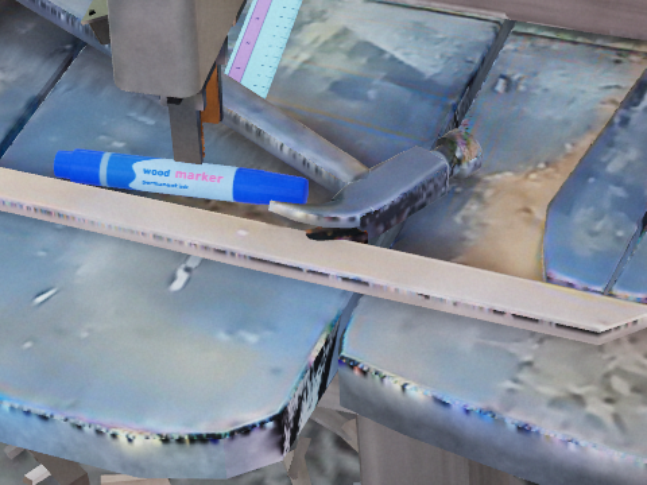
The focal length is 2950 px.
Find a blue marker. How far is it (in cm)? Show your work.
Position in the image: (132, 167)
Endpoints: (54, 162), (234, 184)
Apparent size = √((234 − 54)² + (184 − 162)²) = 181 px
Actual size ≈ 10.3 cm
Depth = focal length × actual size ÷ apparent size = 2950 × 10.3 ÷ 181 = 167.9 cm
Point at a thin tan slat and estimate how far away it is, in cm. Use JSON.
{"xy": [549, 310], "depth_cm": 151.5}
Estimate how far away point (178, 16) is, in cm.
147.7
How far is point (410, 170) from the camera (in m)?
1.595
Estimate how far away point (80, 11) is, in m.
1.718
